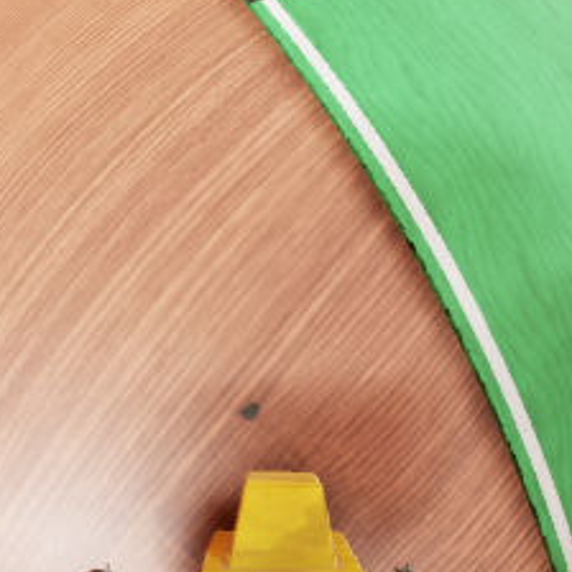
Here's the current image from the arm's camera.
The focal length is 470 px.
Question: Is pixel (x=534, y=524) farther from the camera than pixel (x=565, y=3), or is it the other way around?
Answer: Pixel (x=565, y=3).

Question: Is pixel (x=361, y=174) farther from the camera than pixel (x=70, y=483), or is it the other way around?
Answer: Pixel (x=361, y=174).

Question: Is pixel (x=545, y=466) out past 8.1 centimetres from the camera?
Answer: Yes.

